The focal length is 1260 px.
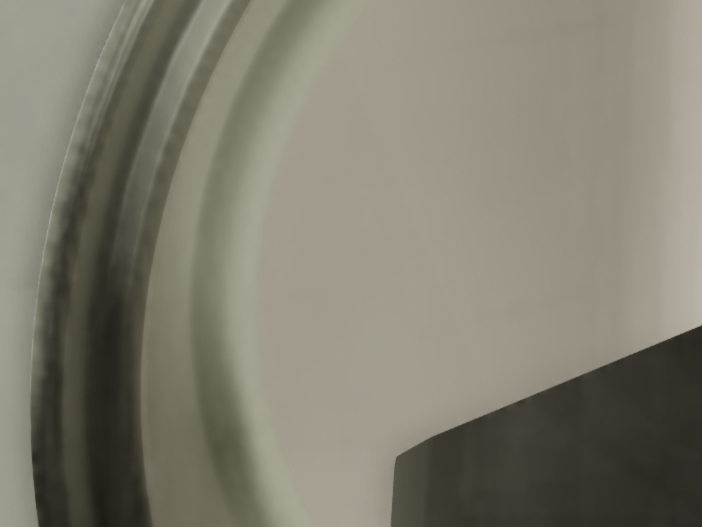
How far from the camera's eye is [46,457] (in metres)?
0.066

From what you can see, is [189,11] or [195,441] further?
[195,441]

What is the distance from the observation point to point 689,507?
1.16 inches

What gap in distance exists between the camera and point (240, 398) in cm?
10.4

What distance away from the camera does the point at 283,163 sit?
4.01 inches

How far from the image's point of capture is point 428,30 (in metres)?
0.101

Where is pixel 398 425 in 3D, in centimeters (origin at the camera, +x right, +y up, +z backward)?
(0.4, -1.4, -10.6)

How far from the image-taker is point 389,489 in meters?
0.106

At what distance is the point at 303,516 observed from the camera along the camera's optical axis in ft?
0.349

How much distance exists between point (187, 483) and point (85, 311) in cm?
2.4

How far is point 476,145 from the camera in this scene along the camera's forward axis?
0.102 metres

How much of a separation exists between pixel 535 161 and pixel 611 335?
1.6 cm

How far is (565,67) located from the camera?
10.2 centimetres

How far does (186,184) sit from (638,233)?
41 mm

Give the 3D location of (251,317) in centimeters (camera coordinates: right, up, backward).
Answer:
(-0.8, -0.4, -10.4)

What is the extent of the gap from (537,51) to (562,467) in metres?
0.067

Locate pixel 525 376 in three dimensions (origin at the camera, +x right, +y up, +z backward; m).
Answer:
(0.014, -0.009, -0.106)

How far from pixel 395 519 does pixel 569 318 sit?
1.21 inches

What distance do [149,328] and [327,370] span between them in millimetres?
31
